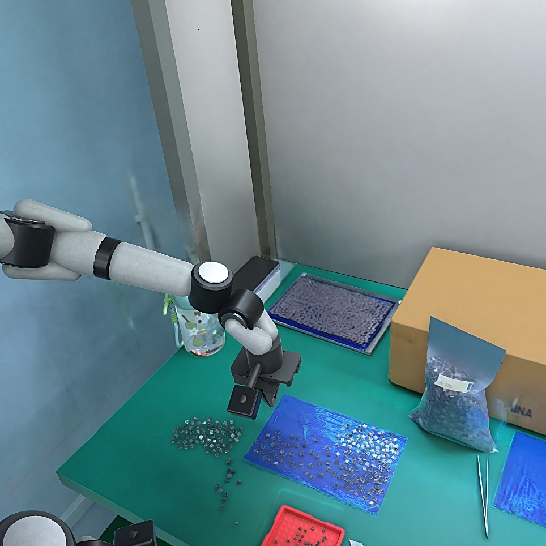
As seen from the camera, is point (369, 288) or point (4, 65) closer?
point (4, 65)

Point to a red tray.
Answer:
(281,527)

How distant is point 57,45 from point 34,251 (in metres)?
0.573

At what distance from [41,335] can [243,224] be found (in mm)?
532

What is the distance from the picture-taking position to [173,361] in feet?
3.615

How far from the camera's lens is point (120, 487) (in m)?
0.874

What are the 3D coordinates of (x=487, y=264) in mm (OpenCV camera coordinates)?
(403, -17, 1026)

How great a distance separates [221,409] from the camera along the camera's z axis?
3.242 feet

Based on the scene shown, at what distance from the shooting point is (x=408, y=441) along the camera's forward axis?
2.951ft

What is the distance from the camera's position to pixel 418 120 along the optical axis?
1005mm

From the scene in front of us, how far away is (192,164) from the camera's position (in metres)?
0.978

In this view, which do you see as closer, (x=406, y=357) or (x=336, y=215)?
(x=406, y=357)

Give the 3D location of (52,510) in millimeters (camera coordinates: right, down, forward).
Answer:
(-570, 612, 1407)

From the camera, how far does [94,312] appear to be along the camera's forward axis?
1.384 metres

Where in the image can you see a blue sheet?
[305, 415]

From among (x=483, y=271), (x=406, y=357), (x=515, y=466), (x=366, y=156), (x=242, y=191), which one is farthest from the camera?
(x=242, y=191)

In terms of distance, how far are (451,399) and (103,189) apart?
3.038 feet

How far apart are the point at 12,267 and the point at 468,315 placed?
717mm

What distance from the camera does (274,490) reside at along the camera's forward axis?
0.847 meters
